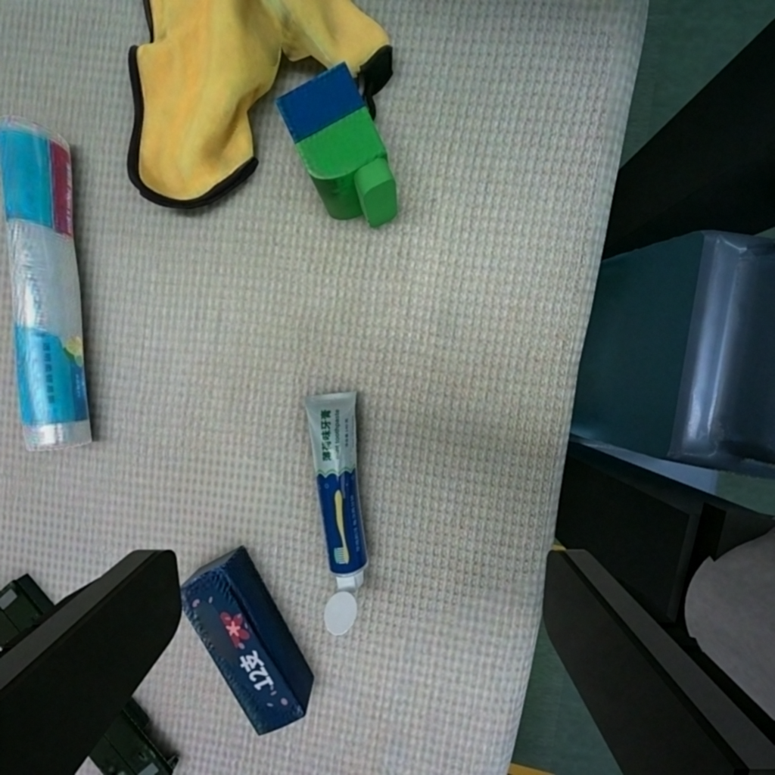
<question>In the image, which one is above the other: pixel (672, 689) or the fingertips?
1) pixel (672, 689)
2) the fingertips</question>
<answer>2) the fingertips</answer>
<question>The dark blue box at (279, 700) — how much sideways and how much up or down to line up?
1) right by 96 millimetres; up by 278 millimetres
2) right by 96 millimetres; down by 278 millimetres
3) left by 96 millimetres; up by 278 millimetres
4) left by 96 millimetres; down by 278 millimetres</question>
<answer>4) left by 96 millimetres; down by 278 millimetres</answer>
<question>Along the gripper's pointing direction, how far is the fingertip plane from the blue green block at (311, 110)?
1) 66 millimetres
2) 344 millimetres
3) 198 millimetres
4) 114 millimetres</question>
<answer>3) 198 millimetres</answer>
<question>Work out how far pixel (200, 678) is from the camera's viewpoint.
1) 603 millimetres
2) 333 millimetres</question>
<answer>2) 333 millimetres</answer>
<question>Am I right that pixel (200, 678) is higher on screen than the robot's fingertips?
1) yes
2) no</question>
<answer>2) no</answer>
